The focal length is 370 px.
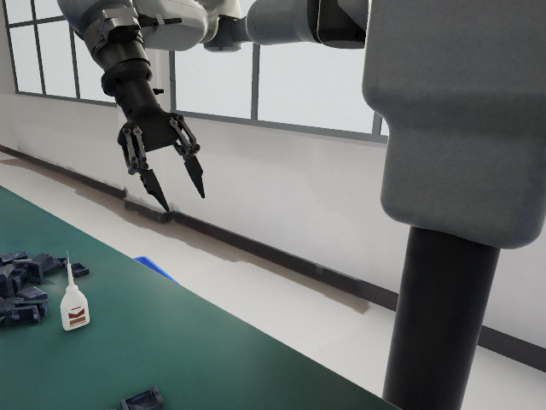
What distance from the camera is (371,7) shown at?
0.501m

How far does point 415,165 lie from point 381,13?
0.203 metres

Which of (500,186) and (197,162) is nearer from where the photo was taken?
(500,186)

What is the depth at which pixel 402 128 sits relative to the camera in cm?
51.6

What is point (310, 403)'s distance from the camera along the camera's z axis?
1.576 ft

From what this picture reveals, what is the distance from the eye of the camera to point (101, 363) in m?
0.530

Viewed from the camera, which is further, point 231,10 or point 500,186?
point 231,10

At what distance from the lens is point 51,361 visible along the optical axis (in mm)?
529

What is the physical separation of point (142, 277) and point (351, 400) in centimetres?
47.6

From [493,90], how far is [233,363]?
19.20 inches

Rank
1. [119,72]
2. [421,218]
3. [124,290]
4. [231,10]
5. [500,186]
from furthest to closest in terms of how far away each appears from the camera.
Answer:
[231,10], [124,290], [421,218], [119,72], [500,186]

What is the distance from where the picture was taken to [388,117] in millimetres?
528

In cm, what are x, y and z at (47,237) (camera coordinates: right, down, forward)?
(-56.1, 8.2, 93.1)

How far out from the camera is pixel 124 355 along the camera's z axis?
0.547 meters

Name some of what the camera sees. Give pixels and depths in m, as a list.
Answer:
- white glue bottle (78,308): 0.594 m

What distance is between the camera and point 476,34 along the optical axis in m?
0.423

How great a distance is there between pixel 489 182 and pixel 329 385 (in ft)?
1.107

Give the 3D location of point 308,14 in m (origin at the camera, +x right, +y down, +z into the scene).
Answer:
(0.057, -0.306, 0.600)
